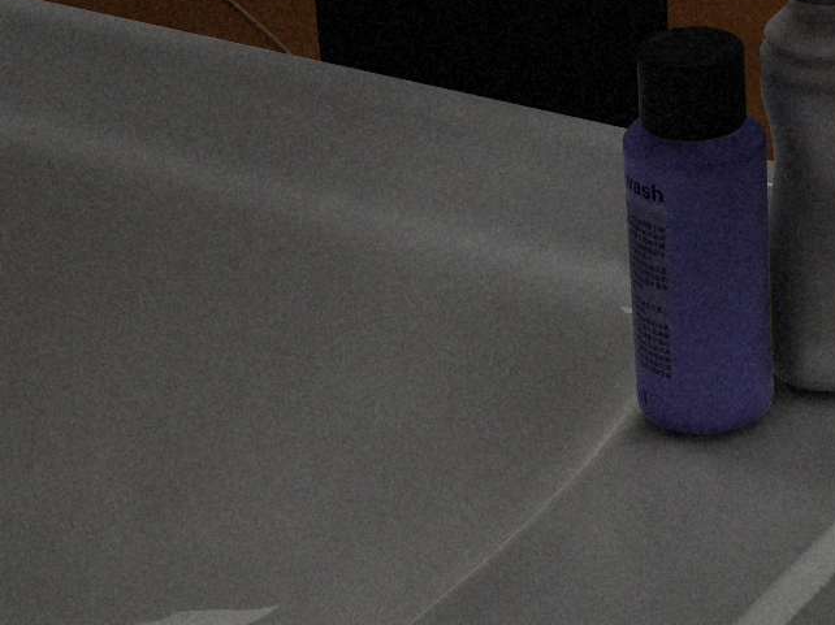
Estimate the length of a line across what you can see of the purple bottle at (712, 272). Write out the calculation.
Physical span ≈ 4.2 cm
Endpoints: (629, 277), (769, 270)
Span in the image = √((769 - 629)² + (277 - 270)²) = 140 px
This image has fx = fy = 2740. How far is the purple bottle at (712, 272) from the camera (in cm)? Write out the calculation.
Distance from the camera = focal length · physical span / span in the image = 2740 · 4.2 / 140 = 82.2 cm
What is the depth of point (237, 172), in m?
1.014
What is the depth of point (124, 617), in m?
0.957
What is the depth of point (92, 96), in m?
1.056
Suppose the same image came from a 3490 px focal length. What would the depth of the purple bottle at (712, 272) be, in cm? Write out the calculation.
Distance from the camera = focal length · physical span / span in the image = 3490 · 4.2 / 140 = 104.7 cm
